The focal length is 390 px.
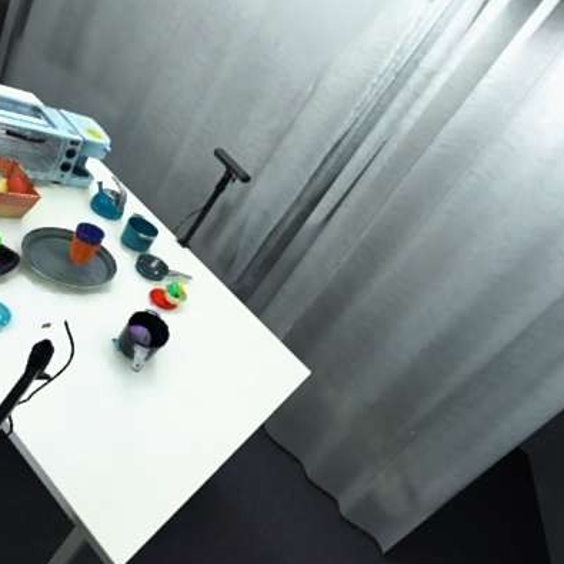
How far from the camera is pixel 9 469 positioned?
4.375 ft

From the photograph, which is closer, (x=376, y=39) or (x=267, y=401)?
(x=267, y=401)

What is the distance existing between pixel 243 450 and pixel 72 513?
55.50 inches

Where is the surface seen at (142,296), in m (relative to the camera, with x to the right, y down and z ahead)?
(-0.440, 0.050, 1.215)

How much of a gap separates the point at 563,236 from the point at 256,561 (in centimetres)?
179.0

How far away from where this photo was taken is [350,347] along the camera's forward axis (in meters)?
1.863

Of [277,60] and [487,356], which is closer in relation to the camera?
[487,356]

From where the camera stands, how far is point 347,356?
188.1cm

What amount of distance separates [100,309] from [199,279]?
464mm

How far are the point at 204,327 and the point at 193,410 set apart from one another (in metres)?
0.342

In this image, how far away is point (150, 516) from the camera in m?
0.735

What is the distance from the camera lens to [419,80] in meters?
1.594

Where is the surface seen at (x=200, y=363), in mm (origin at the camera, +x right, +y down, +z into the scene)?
(-241, 246, 1139)

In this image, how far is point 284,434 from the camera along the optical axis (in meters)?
2.105

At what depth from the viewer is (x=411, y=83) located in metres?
1.595

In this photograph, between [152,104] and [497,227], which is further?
[152,104]

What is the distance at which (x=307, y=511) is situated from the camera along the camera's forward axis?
6.336ft
